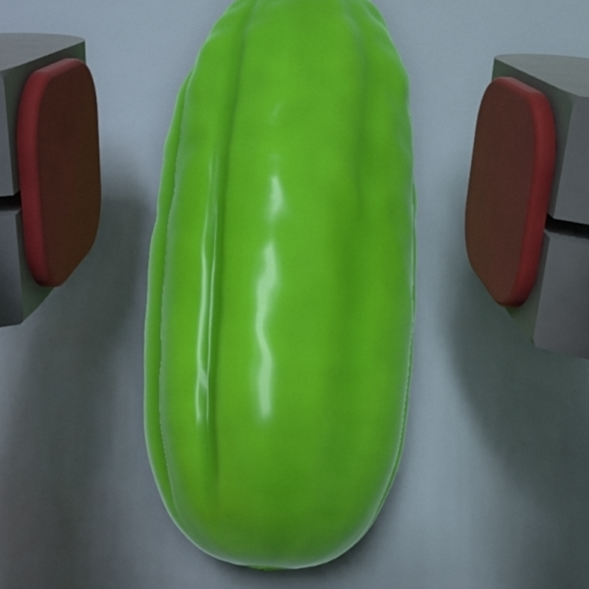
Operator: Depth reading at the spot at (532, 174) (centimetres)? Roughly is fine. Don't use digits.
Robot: Eleven centimetres.
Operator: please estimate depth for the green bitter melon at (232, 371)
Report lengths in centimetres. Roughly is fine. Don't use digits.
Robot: Thirteen centimetres.
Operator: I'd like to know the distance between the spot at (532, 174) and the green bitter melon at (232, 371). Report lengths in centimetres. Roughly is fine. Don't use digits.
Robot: Five centimetres.
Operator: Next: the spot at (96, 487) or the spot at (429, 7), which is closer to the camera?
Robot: The spot at (96, 487).
